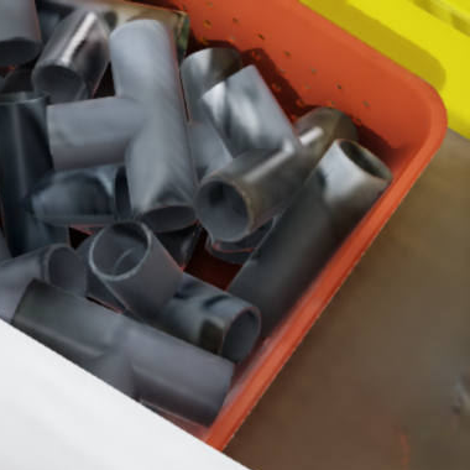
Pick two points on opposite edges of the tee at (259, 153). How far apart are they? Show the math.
Real size ~ 4.9 cm
Edges: (206, 92), (296, 195)
Size in pixels = sqrt((296 - 206)**2 + (195 - 92)**2) = 137 px
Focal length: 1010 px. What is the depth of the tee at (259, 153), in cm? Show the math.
Depth = focal length * real size / size in pixels = 1010 * 4.9 / 137 = 36.1 cm
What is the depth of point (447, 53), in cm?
38.6
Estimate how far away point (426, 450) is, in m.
0.390
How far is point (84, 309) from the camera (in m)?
0.341
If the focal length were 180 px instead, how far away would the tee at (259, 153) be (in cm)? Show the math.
Depth = focal length * real size / size in pixels = 180 * 4.9 / 137 = 6.4 cm
